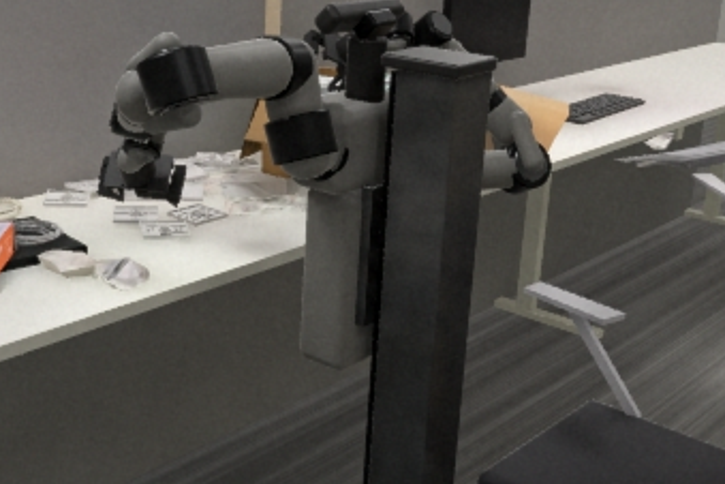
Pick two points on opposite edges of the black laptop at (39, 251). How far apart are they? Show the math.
Actual size: about 14.3 cm
Endpoints: (8, 259), (83, 242)
Apparent size = sqrt((83 - 8)^2 + (259 - 242)^2) = 77 px
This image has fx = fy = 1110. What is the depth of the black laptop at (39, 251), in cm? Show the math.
Depth = focal length * actual size / apparent size = 1110 * 14.3 / 77 = 206.1 cm
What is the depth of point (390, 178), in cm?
159.6
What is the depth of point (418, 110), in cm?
154.3
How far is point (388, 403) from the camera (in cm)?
168.0
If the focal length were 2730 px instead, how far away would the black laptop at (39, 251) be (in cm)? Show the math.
Depth = focal length * actual size / apparent size = 2730 * 14.3 / 77 = 507.0 cm
